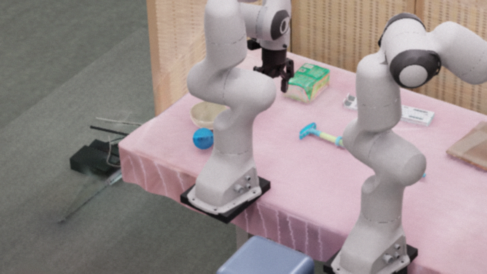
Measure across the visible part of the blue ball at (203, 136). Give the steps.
Actual size ≈ 6.3 cm
Endpoints: (203, 127), (203, 148)
Size in the image = 148 - 127 = 21 px
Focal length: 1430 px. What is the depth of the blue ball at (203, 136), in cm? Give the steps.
Depth = focal length × actual size / size in the image = 1430 × 6.3 / 21 = 429.0 cm
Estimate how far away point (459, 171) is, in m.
4.172
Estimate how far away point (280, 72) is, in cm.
428.6
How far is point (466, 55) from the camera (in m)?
3.417
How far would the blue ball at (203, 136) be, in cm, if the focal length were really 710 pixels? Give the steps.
Depth = focal length × actual size / size in the image = 710 × 6.3 / 21 = 213.0 cm
